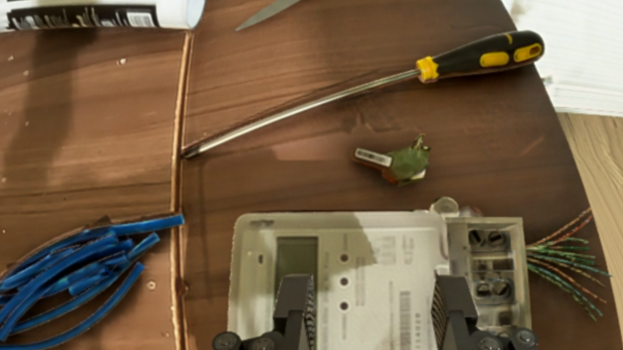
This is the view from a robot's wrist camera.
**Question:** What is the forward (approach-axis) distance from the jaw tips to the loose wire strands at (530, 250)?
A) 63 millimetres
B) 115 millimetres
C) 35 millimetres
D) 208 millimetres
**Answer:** A

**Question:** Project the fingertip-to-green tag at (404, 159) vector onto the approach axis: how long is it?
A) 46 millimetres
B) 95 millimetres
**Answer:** B

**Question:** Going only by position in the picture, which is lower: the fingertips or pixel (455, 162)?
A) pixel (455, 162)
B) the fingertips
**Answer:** B

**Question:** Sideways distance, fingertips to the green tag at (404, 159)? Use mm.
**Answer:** Right by 19 millimetres

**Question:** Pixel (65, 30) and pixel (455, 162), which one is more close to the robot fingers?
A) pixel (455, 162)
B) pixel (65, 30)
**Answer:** A

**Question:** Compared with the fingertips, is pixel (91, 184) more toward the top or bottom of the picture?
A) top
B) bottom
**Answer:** A

